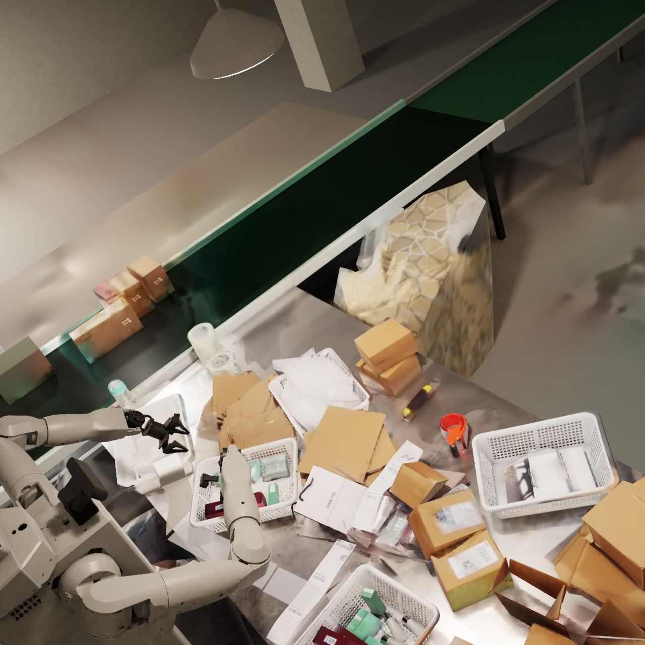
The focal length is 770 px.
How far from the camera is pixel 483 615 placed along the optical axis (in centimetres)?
224.2

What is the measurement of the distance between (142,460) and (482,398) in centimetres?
138.3

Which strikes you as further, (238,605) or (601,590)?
(238,605)

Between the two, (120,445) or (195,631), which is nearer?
(195,631)

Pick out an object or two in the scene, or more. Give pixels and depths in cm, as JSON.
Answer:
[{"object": "carton", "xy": [98, 338], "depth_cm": 382.3}, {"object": "white basket", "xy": [490, 492], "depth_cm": 247.3}, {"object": "white label strip", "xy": [369, 498], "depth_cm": 251.7}]

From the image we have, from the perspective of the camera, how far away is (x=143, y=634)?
2.190 m

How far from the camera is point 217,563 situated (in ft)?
6.776

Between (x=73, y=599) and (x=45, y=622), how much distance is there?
127mm

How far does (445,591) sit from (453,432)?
1.992 ft

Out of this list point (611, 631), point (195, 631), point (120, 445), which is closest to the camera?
point (611, 631)

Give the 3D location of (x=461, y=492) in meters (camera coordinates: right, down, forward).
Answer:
(0.430, 0.526, 2.396)

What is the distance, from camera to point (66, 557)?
194.0 cm

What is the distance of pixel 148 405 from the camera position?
10.732 feet

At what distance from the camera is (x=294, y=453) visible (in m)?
2.809

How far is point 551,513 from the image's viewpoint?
2.420 metres

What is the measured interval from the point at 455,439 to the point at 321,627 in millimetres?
796

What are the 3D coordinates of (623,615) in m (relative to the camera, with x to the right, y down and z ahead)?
(0.756, 0.737, 1.947)

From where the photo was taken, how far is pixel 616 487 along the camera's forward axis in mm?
2206
